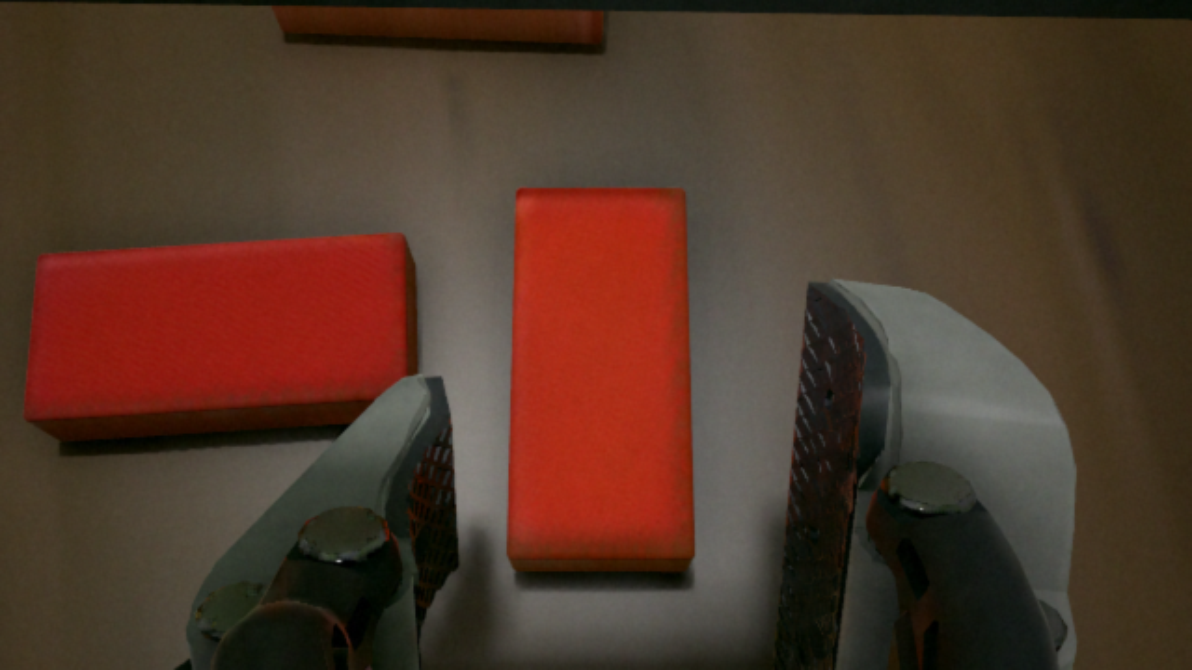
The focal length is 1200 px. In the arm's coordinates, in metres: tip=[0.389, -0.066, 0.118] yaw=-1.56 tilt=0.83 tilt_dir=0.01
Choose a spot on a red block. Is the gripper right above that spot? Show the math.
Red block: pixel (611, 298)
Spot straight below the gripper: (615, 454)
Error right in the picture ~ -0.001 m
Error up in the picture ~ 0.026 m
Picture right, in the arm's axes = (cos(yaw), sin(yaw)) = (cos(-1.56), sin(-1.56)) = (0.011, -1.000)
Picture up, in the arm's axes = (-sin(yaw), cos(yaw)) = (1.000, 0.011)
Move = error right * picture right + error up * picture up = -0.001 * (0.011, -1.000) + 0.026 * (1.000, 0.011) = (0.026, 0.001) m
New position = tip + move = (0.389, -0.066) + (0.026, 0.001) = (0.415, -0.065) m
Distance to move = sqrt(0.026**2 + 0.001**2) = 0.026 m
Lined up (within 0.02 m)? 0.026 >= 0.02, so no
